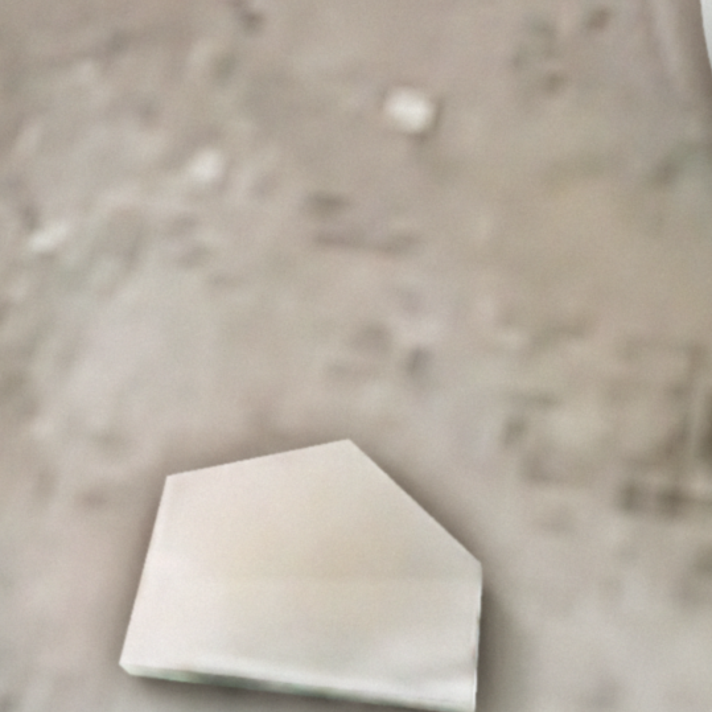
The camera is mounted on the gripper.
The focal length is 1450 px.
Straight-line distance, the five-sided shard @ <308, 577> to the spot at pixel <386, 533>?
1.5 centimeters.

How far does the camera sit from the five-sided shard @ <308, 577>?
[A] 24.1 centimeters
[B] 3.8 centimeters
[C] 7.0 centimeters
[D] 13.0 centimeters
[A] 24.1 centimeters

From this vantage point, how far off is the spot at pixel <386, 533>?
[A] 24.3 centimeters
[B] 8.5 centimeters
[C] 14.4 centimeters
[A] 24.3 centimeters

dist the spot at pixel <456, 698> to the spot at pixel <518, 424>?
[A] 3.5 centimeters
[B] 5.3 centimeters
[B] 5.3 centimeters

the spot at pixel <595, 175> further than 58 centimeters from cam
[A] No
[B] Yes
[A] No

